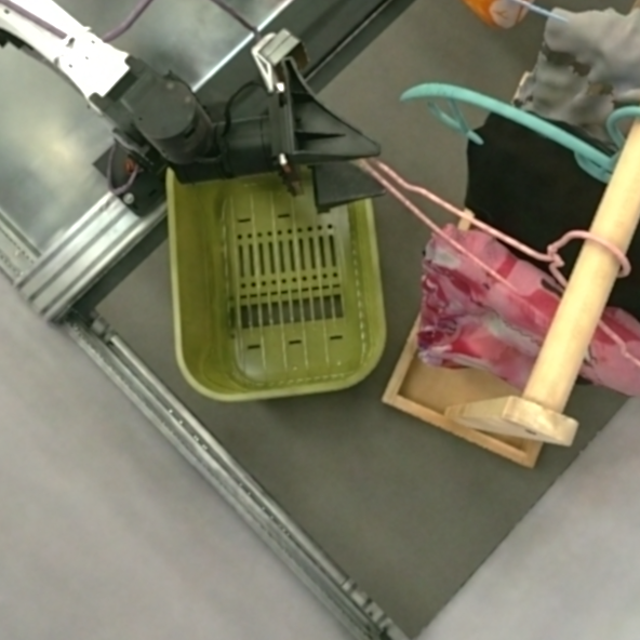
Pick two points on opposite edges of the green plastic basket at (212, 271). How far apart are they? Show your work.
Actual size ≈ 28.0 cm
Edges: (171, 286), (380, 275)
Size in pixels = sqrt((380 - 171)^2 + (286 - 275)^2) = 209 px
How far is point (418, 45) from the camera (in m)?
1.111
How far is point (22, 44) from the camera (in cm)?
74.9
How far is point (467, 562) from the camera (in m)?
0.950
